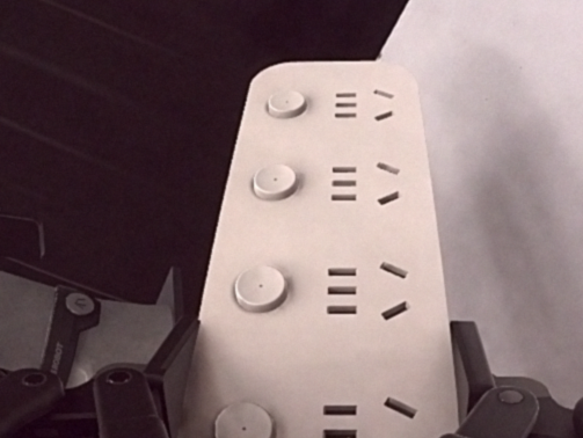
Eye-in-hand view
**Question:** Find the depth of the spot at pixel x=540, y=71. Measure in centimetres.
**Answer:** About 24.2 cm.

**Question:** how far is it the spot at pixel x=87, y=59 to the spot at pixel x=540, y=71
Measure in centimetres.
**Answer:** Straight line: 123.7 cm.

**Question:** Say the depth of the spot at pixel x=459, y=2. Measure in centimetres.
**Answer:** Approximately 31.9 cm.

**Question:** Depth ordering question: the spot at pixel x=423, y=409 in front of the spot at pixel x=497, y=347 relative to the camera? Return a boolean.
**Answer:** True

**Question:** Which is the closer of the two, the spot at pixel x=87, y=59 or the spot at pixel x=94, y=271?
**Answer:** The spot at pixel x=87, y=59 is the nearer one.

**Question:** Give the depth of the spot at pixel x=184, y=108 relative to the camera. Measure in centimetres.
**Answer:** Estimated at 137.4 cm.

**Question:** What is the true 3D distance from the spot at pixel x=423, y=409 to the spot at pixel x=94, y=271, in centimetres?
**Answer:** Looks like 166.2 cm.

